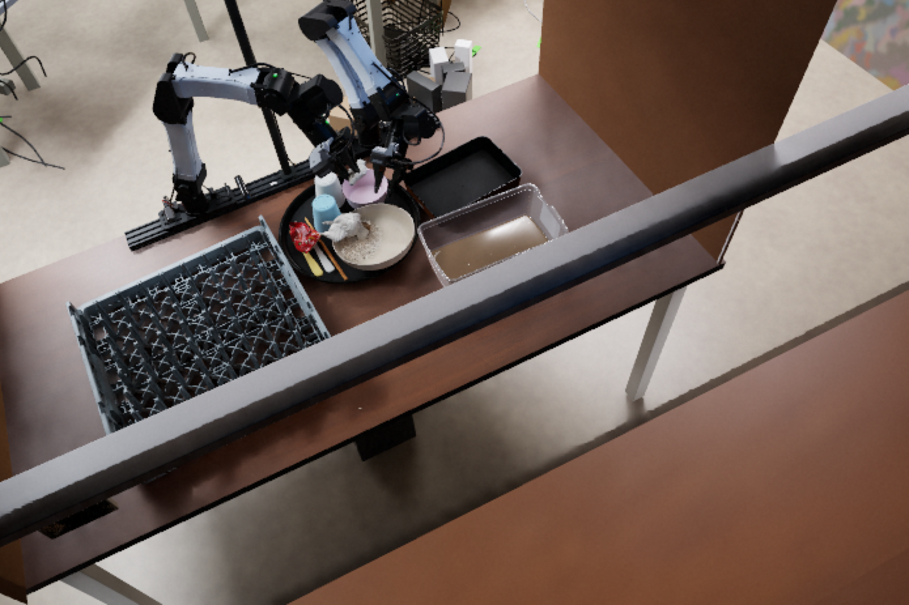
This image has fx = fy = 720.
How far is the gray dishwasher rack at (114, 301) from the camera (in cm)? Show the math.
Actual size ≈ 50.3 cm
Edge pixels: (86, 368), (296, 276)
Size in the image = √((296 - 86)² + (368 - 276)²) = 229 px
Depth = focal length · actual size / size in the image = 720 · 50.3 / 229 = 158.1 cm
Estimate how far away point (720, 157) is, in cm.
153.3
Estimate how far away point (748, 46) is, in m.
1.334
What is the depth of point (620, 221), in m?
1.300
